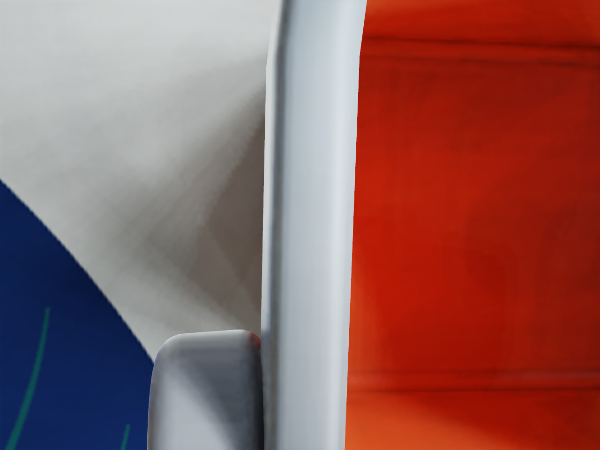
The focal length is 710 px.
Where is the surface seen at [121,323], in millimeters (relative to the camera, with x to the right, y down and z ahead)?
(-53, 29, 213)

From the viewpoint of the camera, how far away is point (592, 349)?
0.728 ft

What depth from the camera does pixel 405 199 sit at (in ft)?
0.686

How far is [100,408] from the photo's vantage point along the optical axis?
0.710ft

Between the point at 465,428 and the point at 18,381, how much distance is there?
130 mm

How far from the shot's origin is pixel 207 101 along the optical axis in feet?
0.680

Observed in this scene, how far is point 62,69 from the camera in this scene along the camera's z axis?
20.0 centimetres

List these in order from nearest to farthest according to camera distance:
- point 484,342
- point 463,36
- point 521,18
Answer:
1. point 521,18
2. point 463,36
3. point 484,342

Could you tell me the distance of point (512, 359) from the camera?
220 millimetres

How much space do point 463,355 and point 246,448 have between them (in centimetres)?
16.4

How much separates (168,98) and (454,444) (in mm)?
123

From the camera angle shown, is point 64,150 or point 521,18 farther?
point 64,150

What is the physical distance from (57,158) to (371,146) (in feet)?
0.295

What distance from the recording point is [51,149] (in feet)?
0.667

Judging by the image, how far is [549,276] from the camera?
0.712 feet

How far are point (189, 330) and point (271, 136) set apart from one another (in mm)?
163

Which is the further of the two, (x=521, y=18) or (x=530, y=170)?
(x=530, y=170)

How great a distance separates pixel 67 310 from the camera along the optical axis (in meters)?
0.211

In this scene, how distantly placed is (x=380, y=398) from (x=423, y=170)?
6.8cm

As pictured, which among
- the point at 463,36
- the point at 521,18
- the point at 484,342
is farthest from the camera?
the point at 484,342

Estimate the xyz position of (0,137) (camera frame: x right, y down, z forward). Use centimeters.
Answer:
(-8.5, -2.5, 20.2)

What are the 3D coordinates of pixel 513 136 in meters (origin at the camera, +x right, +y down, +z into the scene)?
(0.063, -0.026, 0.210)
